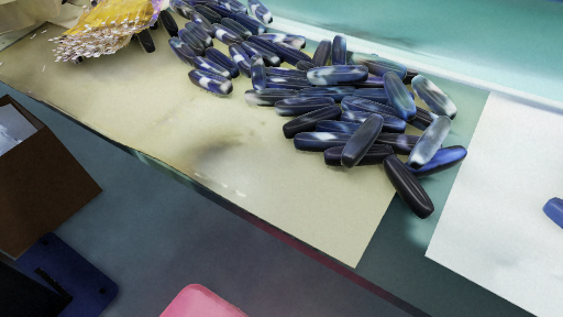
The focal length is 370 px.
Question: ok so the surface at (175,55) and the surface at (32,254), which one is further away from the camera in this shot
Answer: the surface at (32,254)

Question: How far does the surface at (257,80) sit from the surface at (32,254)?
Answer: around 1.204 metres

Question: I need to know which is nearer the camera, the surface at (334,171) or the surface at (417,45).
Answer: the surface at (334,171)

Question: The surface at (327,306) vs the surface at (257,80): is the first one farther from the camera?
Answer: yes

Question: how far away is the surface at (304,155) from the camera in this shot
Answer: around 0.595 metres

